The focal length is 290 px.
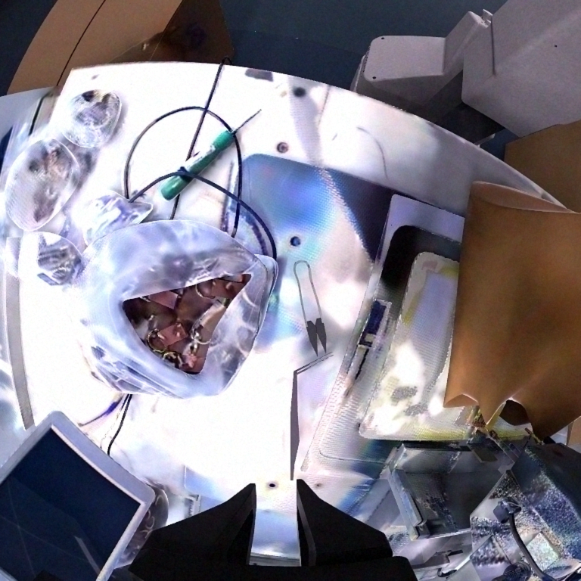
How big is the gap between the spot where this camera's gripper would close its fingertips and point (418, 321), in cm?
22.2

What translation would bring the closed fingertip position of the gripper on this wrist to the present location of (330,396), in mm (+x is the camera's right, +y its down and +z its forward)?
(51, 14, 175)

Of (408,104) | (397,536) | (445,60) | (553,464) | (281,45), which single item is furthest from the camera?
(281,45)

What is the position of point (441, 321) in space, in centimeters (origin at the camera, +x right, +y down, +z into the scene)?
(16.2, 3.3, 27.8)

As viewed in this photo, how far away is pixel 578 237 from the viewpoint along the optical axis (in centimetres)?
15.1

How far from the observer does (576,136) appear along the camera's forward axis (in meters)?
0.556

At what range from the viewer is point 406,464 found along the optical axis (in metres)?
0.298

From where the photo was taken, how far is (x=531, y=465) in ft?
0.533

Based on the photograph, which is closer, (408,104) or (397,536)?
(397,536)

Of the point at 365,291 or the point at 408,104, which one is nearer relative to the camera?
the point at 365,291

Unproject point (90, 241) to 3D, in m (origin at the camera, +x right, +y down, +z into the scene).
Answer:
(-0.212, -0.052, 0.250)

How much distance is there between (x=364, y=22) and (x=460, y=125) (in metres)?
0.986

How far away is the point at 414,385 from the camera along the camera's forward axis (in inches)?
11.44

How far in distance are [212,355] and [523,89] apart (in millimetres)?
582

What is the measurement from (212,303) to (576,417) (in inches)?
17.55

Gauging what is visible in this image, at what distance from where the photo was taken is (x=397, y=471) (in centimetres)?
28.8

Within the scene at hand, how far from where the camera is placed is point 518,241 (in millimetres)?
184

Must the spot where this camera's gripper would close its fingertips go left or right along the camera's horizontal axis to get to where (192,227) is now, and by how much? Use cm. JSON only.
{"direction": "left", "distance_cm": 7.8}

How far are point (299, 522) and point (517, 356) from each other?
0.782 ft

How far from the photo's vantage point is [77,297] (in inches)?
9.47

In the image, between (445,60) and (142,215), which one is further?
(445,60)

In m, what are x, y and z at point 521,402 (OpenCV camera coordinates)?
(0.268, 0.130, 0.239)

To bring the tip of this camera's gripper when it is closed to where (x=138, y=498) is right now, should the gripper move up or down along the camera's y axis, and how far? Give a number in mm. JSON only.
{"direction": "down", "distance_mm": 114}

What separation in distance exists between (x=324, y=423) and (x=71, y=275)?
32.2 centimetres

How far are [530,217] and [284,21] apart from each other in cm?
140.7

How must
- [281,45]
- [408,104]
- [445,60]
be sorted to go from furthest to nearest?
[281,45], [408,104], [445,60]

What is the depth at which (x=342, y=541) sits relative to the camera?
0.052 meters
